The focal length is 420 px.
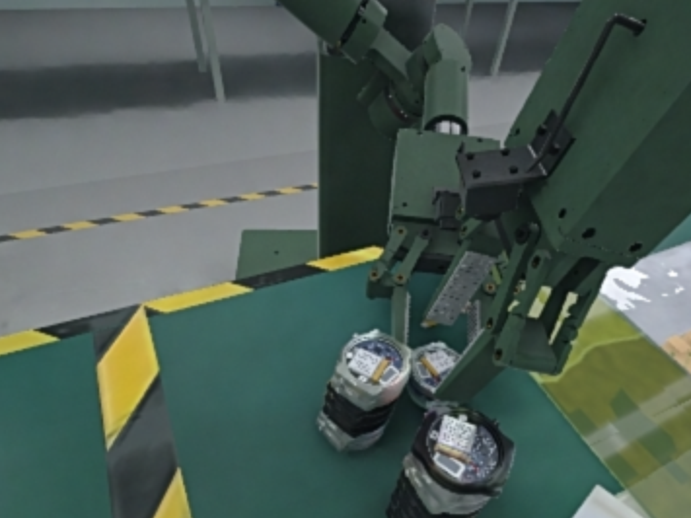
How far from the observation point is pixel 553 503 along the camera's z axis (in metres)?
0.242

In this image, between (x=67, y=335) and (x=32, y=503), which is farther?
(x=67, y=335)

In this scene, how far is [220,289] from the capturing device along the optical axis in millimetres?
385

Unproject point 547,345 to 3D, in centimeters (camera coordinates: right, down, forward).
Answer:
(10.1, 4.5, 19.6)

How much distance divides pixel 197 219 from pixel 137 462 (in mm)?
1592

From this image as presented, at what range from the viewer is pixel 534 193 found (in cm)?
19.3

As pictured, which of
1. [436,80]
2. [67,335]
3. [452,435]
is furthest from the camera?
[436,80]

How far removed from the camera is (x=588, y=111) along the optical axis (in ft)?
0.562

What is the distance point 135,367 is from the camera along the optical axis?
315 mm

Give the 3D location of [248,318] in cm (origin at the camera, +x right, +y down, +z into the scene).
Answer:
(-8.2, 5.6, 35.9)

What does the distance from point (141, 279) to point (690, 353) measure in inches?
59.33

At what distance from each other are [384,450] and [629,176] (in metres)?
0.214

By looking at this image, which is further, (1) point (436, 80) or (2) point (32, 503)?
(1) point (436, 80)

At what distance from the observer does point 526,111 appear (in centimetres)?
22.1

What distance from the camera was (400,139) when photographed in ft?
1.286

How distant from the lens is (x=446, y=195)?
32.1 cm

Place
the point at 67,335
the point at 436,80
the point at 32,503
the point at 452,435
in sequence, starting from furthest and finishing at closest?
the point at 436,80 → the point at 67,335 → the point at 32,503 → the point at 452,435

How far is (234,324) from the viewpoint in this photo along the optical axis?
353 millimetres

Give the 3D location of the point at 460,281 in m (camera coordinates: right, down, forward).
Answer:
(0.079, 0.019, 0.281)

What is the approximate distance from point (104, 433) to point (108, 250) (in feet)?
4.878

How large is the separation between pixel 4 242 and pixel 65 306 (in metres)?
0.445

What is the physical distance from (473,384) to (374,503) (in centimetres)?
9.8

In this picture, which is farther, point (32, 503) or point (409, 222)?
point (409, 222)
